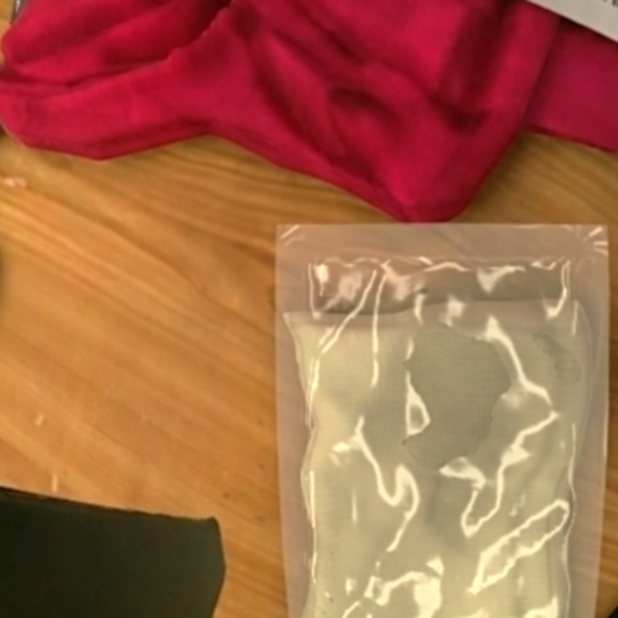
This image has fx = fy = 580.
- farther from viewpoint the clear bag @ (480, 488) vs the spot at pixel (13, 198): spot at pixel (13, 198)
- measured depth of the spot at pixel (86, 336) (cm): 17
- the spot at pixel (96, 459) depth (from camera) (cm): 17
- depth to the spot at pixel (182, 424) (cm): 16
